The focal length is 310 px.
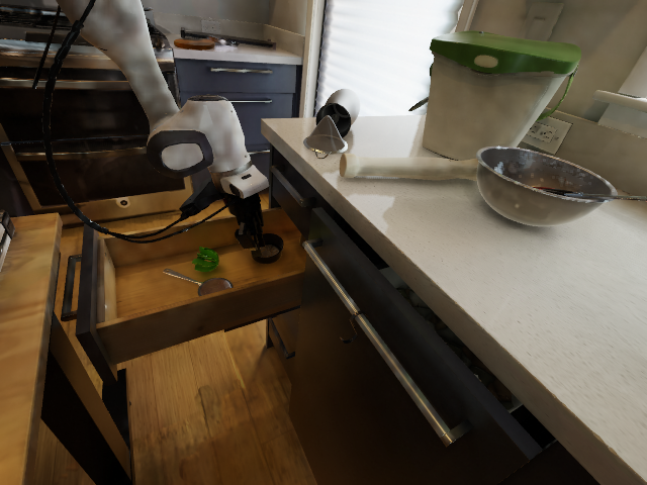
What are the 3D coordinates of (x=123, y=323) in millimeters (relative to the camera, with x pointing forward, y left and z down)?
(529, 337, 137)

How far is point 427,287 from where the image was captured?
0.377m

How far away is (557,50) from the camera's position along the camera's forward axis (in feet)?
1.969

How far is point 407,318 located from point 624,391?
0.642ft

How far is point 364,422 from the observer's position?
526mm

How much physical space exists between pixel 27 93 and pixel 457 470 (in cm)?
186.5

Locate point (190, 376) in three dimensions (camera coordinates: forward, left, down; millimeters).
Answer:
(1168, 495, 499)

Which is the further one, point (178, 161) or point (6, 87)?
point (6, 87)

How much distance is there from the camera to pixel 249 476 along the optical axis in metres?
0.947

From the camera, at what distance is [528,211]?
1.489 feet

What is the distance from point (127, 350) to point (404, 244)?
0.522 m

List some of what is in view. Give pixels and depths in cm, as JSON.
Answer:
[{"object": "mesh strainer", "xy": [325, 133], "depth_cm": 63.3}, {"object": "white bin", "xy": [490, 107], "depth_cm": 61.1}, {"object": "steel mixing bowl", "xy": [519, 172], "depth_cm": 58.0}, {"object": "rolling pin", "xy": [392, 166], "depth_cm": 55.7}]

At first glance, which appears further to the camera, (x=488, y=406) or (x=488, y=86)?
(x=488, y=86)

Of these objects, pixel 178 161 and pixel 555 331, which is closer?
pixel 555 331

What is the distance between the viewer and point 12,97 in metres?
1.271

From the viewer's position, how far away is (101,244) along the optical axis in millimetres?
669

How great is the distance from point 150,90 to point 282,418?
1044 millimetres

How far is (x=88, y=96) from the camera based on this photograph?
138.7 centimetres
